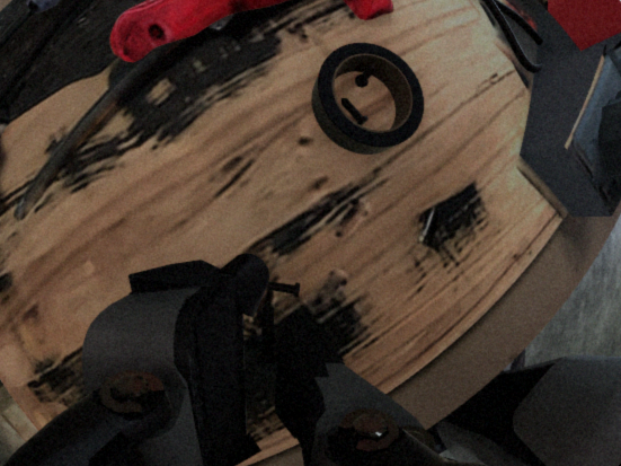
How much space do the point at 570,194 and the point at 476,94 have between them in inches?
3.56

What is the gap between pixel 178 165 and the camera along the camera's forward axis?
11.8 cm

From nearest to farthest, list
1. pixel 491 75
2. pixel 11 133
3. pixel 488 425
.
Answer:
pixel 11 133 → pixel 491 75 → pixel 488 425

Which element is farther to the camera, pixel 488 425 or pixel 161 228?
pixel 488 425

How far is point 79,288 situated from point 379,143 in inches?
6.02

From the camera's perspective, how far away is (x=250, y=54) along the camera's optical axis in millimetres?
120

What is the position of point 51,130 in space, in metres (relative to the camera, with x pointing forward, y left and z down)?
(0.105, 0.130, -0.052)

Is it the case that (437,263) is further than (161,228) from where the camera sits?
Yes

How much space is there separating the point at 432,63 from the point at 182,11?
0.13 meters

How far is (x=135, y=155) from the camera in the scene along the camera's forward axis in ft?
0.38

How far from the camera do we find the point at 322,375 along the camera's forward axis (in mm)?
60

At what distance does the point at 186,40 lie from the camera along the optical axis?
114 mm

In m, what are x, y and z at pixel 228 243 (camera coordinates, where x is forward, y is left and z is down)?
(0.124, 0.035, 0.004)

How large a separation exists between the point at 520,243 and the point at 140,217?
0.669ft

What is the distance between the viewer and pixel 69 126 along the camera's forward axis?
4.20 inches

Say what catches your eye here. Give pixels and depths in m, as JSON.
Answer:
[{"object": "black tape roll", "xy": [370, 142], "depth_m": 0.113}, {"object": "red curved handle", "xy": [177, 17], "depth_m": 0.101}]

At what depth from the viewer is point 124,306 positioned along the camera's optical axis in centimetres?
4.3

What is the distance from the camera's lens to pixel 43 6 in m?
0.09
